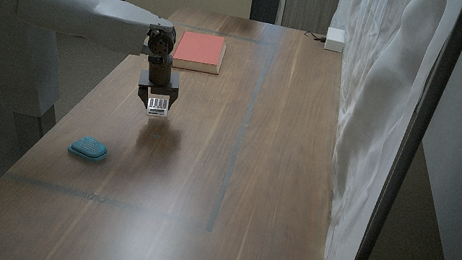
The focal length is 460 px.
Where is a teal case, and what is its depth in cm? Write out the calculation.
Pixel: (95, 152)
Edges: (73, 142), (106, 155)
Apparent span = √((106 - 73)² + (155 - 142)²) = 35 px
Physical span ≈ 9.0 cm
Depth = focal length × physical span / apparent span = 460 × 9.0 / 35 = 118.3 cm
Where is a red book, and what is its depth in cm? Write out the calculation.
Pixel: (198, 50)
Edges: (175, 48), (223, 56)
Apparent span = √((223 - 175)² + (56 - 48)²) = 49 px
Physical span ≈ 17.8 cm
Depth = focal length × physical span / apparent span = 460 × 17.8 / 49 = 167.1 cm
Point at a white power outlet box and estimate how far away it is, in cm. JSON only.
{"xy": [337, 43], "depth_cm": 183.3}
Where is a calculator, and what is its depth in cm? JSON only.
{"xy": [154, 110], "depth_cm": 123.9}
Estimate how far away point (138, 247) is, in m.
0.920
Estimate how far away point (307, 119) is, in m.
1.401
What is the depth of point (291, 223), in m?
1.028
